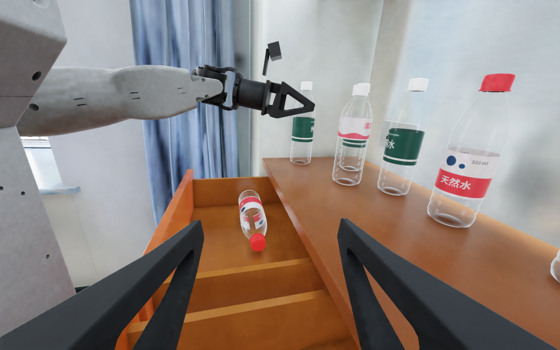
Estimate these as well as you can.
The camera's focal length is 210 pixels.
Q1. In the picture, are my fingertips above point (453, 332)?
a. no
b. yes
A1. b.

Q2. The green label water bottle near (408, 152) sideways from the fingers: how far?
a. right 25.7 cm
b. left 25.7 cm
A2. a.

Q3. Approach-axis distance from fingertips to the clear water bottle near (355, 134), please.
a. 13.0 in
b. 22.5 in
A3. a.

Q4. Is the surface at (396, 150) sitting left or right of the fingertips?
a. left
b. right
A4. b.

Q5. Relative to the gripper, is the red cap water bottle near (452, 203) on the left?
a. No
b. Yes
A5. a.

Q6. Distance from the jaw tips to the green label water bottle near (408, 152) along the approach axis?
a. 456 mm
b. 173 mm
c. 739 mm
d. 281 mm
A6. d.

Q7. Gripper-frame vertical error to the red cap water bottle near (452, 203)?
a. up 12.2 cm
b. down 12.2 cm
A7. b.

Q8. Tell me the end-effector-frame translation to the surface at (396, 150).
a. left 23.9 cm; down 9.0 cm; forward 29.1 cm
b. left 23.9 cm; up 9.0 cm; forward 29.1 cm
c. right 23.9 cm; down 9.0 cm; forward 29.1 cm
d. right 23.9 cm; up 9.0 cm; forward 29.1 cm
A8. c.

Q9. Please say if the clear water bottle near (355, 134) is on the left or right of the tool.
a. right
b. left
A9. a.

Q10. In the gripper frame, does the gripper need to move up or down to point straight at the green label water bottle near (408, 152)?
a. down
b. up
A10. a.

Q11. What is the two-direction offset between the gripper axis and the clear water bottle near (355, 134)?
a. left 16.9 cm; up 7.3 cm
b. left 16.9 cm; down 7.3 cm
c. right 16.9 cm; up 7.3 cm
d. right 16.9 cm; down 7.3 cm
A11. d.

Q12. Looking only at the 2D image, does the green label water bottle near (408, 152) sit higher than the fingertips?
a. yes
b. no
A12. a.

